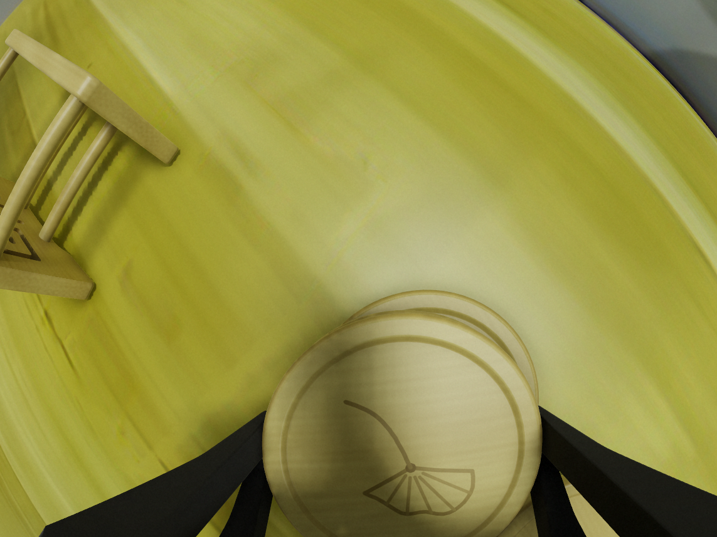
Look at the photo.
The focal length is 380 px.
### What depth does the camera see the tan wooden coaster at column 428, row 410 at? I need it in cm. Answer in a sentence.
Along the camera's viewing axis, the tan wooden coaster at column 428, row 410 is 9.2 cm out.

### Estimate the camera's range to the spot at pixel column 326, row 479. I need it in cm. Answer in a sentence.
From the lens, the spot at pixel column 326, row 479 is about 9.1 cm away.

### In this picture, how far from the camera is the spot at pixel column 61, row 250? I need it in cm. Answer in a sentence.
The camera is separated from the spot at pixel column 61, row 250 by 13.8 cm.

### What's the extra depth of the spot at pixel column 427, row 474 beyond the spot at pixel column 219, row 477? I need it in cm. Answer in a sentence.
Relative to the camera, the spot at pixel column 427, row 474 is deeper than the spot at pixel column 219, row 477 by 2.0 cm.

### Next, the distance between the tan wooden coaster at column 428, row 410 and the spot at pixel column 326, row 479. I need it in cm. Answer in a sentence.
The segment joining the tan wooden coaster at column 428, row 410 and the spot at pixel column 326, row 479 has a length of 3.4 cm.

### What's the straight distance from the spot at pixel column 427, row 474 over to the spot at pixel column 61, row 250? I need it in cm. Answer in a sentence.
The vector from the spot at pixel column 427, row 474 to the spot at pixel column 61, row 250 has a length of 17.5 cm.

